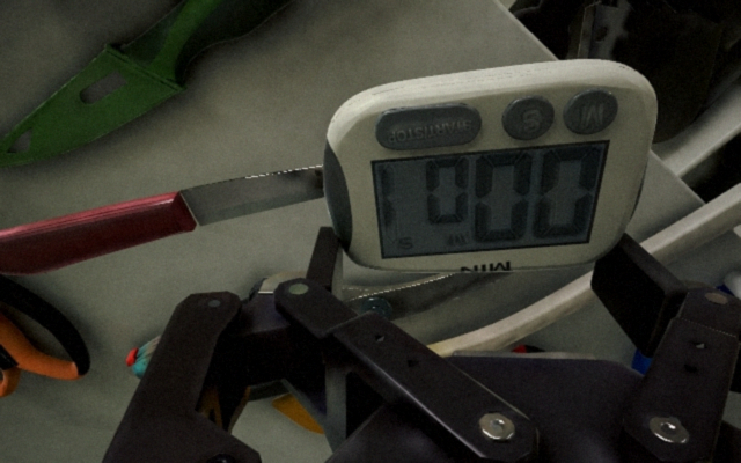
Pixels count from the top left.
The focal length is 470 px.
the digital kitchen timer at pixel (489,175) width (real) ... 8.7 cm.
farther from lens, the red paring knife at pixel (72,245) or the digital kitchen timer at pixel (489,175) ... The red paring knife.
